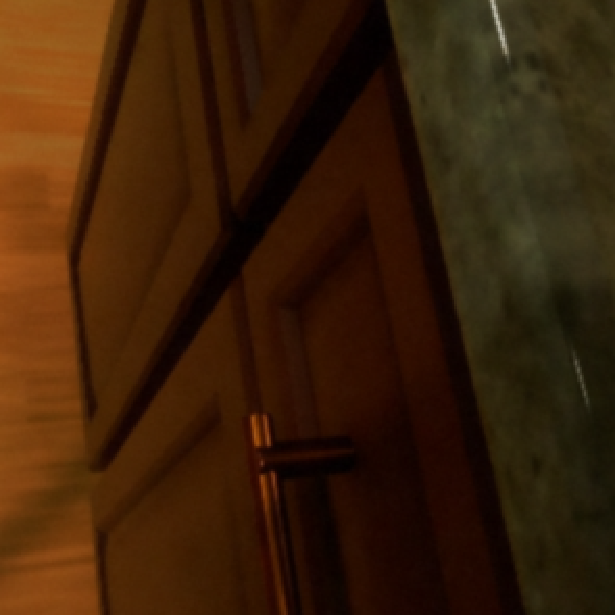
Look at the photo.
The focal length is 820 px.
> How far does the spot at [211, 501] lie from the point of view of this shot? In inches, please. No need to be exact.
16 in.
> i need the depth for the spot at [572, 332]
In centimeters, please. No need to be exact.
14 cm.
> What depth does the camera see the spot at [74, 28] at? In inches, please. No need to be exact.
48 in.
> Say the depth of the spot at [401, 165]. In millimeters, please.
221 mm.
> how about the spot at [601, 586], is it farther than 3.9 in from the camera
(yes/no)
Yes.
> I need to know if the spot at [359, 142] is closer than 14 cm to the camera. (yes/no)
No.
